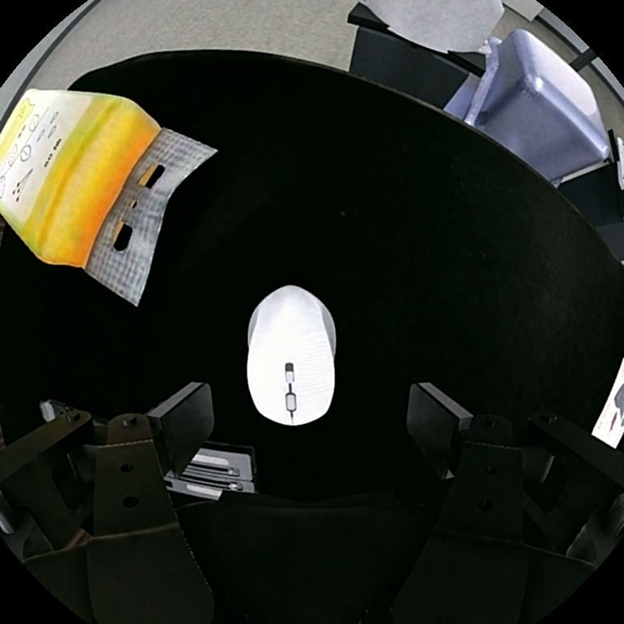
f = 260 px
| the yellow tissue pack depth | 0.113 m |
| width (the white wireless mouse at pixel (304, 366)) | 0.056 m |
